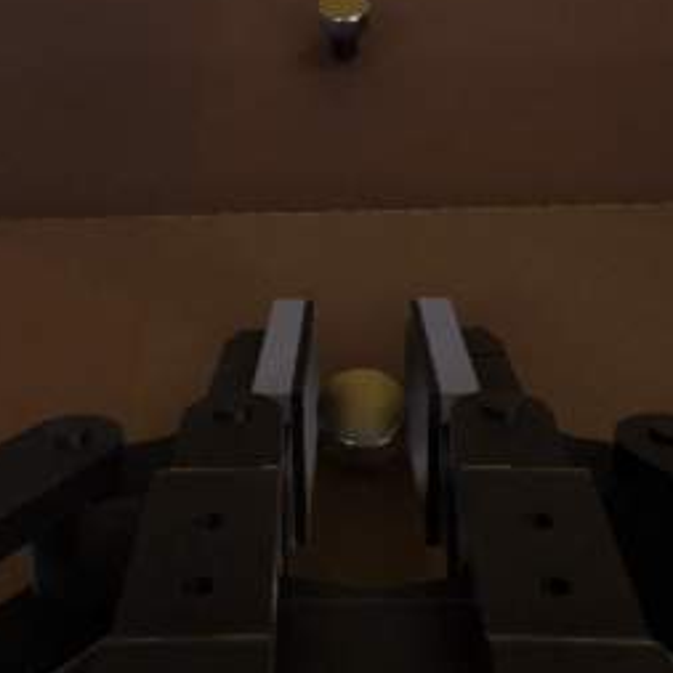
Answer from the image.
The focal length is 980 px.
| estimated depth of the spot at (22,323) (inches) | 7.6 |
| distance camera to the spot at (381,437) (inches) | 6.1 |
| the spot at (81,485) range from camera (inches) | 4.2 |
